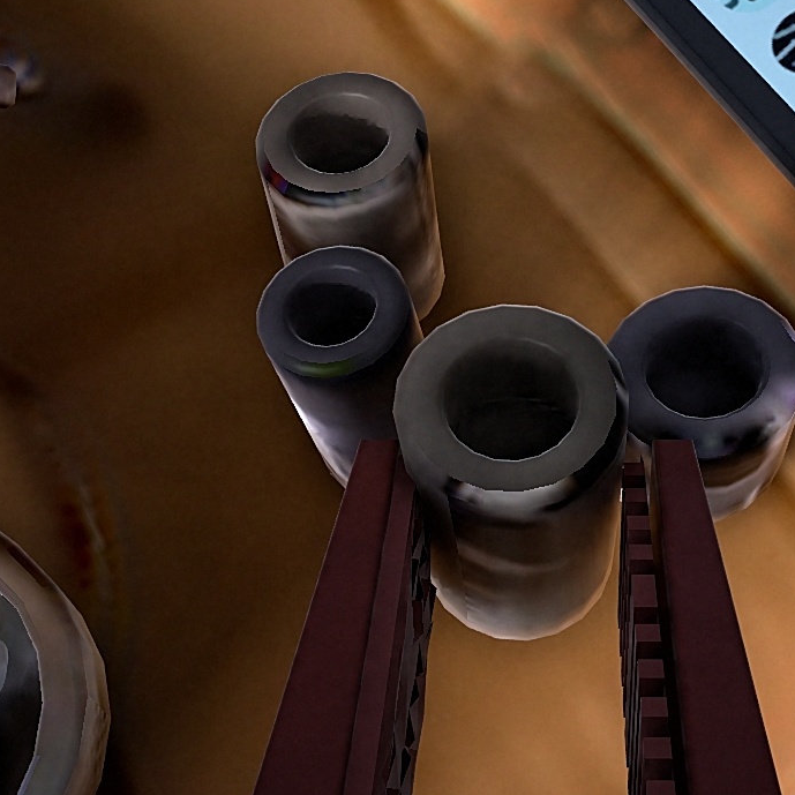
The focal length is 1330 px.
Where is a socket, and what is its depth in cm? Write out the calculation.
Pixel: (523, 550)
Edges: (420, 493), (625, 446)
Span in pixels = sqrt((625 - 420)^2 + (493 - 446)^2) = 210 px
Actual span ≈ 1.9 cm
Distance from the camera = focal length * actual span / span in pixels = 1330 * 1.9 / 210 = 12.0 cm
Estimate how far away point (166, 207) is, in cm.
20.3
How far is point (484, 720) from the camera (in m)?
0.165
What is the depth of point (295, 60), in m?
0.214
